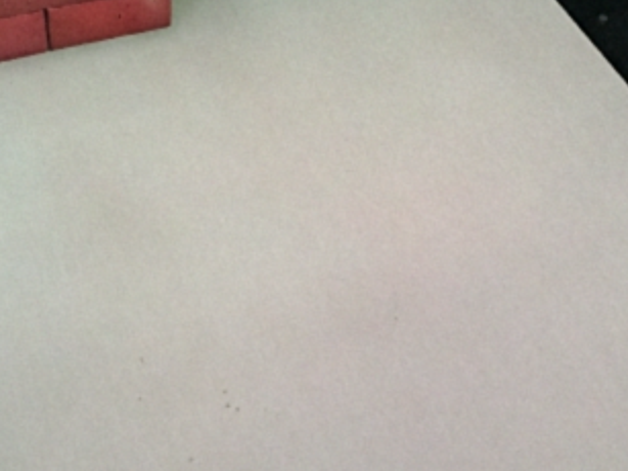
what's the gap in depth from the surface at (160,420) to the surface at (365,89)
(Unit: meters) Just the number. 0.264
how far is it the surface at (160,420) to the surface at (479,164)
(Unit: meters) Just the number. 0.382
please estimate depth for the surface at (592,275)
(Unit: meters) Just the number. 1.150
